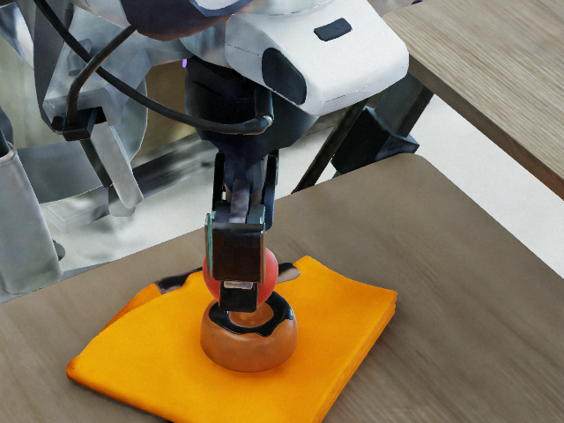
Depth estimate for pixel (367, 11), please. No need to be exact. Approx. 87 centimeters
Depth estimate for pixel (415, 267), please. No need to be exact. Approx. 116 centimeters
Depth estimate for pixel (10, 368), please. No need to be exact. Approx. 107 centimeters
Depth estimate for pixel (411, 6), please. No need to be exact. Approx. 118 centimeters
